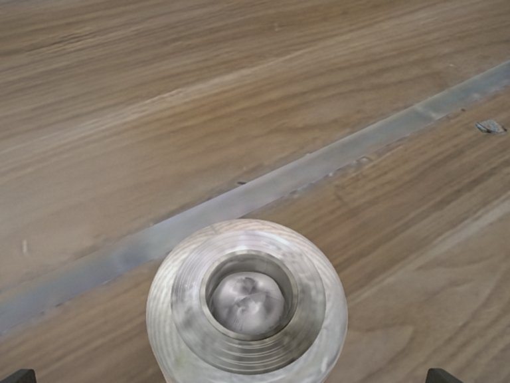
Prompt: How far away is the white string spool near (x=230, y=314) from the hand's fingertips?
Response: 1.7 cm

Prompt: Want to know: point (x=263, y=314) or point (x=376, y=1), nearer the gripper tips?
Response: point (x=263, y=314)

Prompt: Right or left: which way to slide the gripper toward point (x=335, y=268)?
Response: right

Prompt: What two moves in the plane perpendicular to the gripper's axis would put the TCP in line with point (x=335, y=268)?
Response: right: 4.8 cm, down: 3.9 cm

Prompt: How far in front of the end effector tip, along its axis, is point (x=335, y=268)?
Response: 11.6 cm

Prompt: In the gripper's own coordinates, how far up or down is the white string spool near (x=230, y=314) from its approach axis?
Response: up: 1.6 cm

